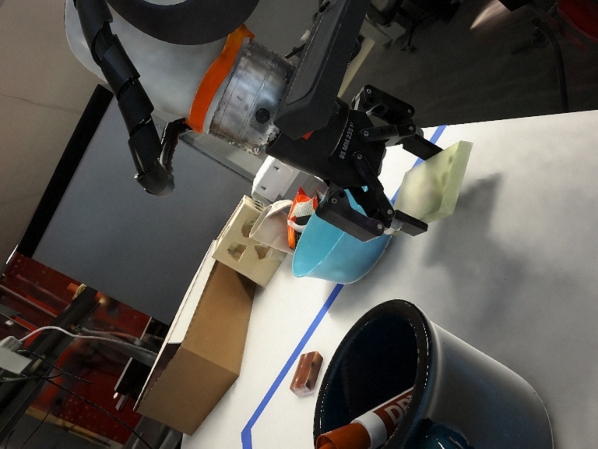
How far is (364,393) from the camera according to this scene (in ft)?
0.912

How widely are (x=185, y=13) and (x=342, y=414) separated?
253mm

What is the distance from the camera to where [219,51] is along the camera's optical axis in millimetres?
323

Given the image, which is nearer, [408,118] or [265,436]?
[408,118]

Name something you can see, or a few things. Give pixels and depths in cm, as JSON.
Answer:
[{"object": "cardboard box", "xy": [197, 354], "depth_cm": 74.7}]

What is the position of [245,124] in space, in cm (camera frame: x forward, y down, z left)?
(33.8, -8.1, 4.3)

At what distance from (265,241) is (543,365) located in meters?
0.617

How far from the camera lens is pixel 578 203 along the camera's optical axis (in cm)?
29.0

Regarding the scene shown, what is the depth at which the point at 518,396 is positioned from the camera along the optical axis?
22.2 cm

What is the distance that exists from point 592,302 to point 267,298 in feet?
2.267

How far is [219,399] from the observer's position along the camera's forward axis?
791 mm

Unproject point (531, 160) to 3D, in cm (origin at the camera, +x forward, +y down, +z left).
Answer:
(35.9, -5.5, -20.0)

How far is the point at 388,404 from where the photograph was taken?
0.233 m

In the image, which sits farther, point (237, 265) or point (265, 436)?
point (237, 265)

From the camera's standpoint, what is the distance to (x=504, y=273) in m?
0.317

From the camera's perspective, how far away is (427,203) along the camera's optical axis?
1.275ft

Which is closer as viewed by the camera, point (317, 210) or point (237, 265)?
point (317, 210)

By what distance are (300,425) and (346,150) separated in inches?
12.18
